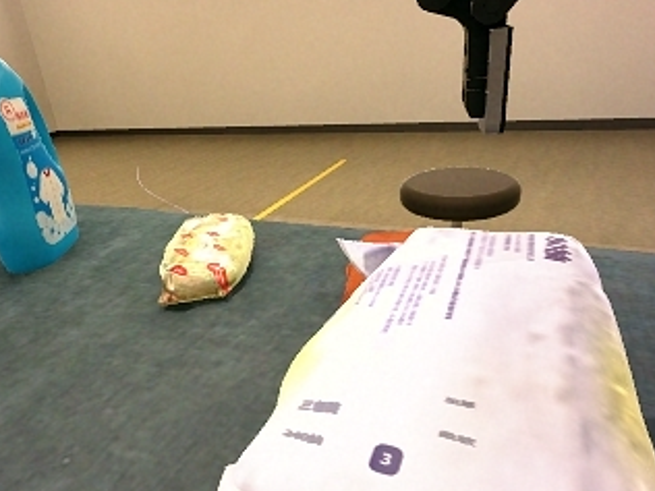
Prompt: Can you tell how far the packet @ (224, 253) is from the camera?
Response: 42.9 cm

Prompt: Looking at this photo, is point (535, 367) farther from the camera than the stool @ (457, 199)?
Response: No

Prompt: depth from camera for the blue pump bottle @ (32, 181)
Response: 47.9 cm

